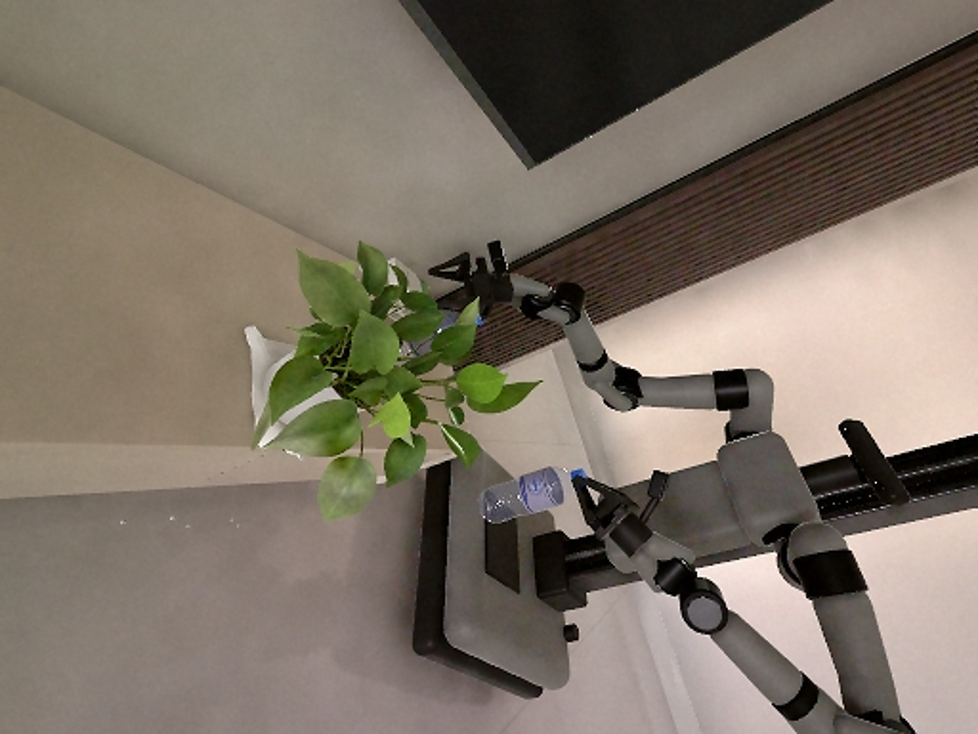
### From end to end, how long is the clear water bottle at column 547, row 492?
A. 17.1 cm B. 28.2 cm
A

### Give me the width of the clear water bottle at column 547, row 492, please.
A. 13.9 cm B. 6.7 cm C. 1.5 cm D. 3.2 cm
B

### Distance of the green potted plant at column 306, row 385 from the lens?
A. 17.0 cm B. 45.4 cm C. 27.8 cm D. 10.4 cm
B

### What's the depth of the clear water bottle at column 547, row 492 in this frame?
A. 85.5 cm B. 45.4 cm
A

